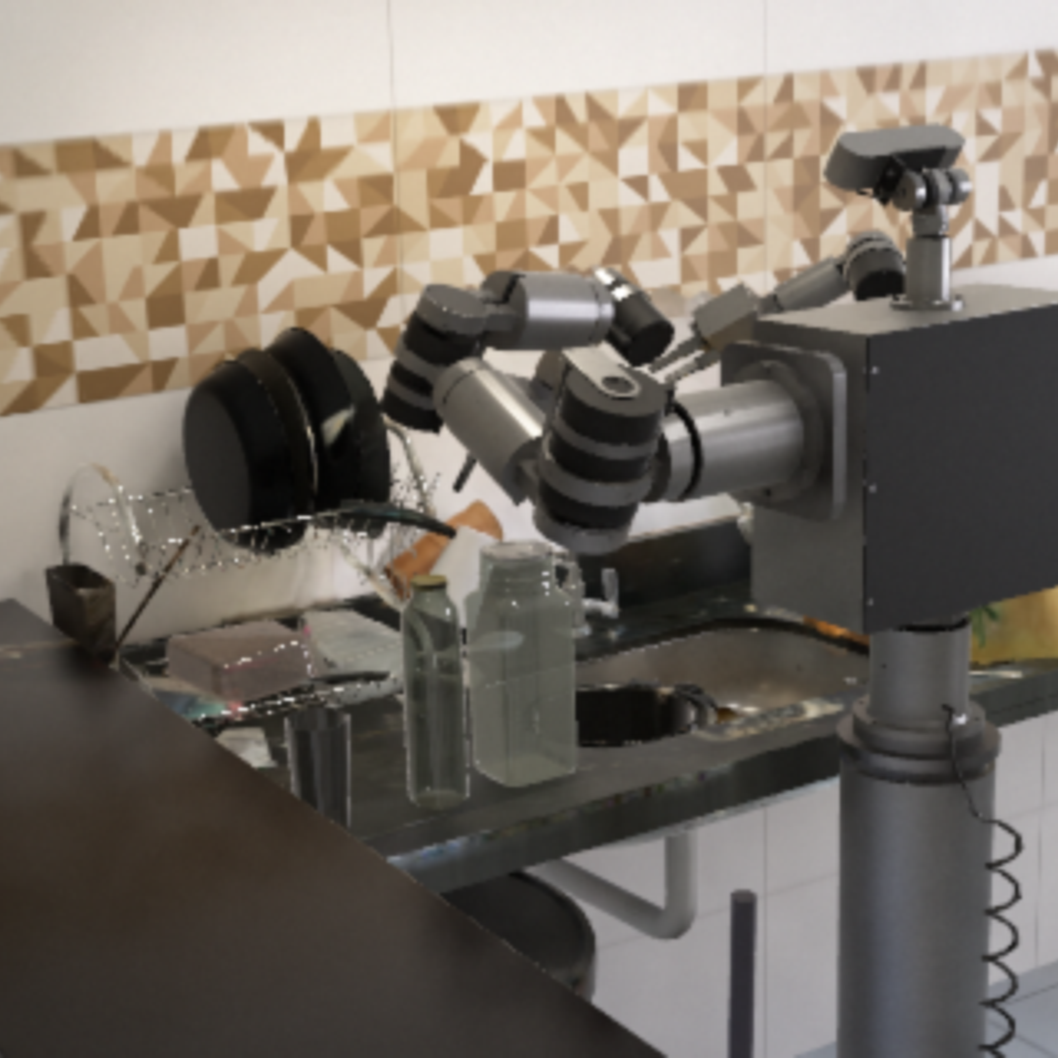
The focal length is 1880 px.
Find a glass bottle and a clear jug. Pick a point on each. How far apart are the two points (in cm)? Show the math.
Glass bottle: pixel (438, 748), depth ≈ 211.8 cm
Clear jug: pixel (510, 748), depth ≈ 216.9 cm
Offset in the image plane ≈ 8.9 cm
Depth offset = 216.9 - 211.8 = 5.1 cm
Total distance = √(offset in the image plane² + depth offset²) = √(8.9² + 5.1²) = 10.3 cm
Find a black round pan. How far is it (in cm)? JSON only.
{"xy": [256, 464], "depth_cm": 225.2}
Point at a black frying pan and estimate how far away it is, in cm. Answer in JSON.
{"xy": [322, 401], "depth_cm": 227.4}
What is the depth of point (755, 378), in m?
1.851
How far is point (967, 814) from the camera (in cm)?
196.7
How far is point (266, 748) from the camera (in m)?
2.350
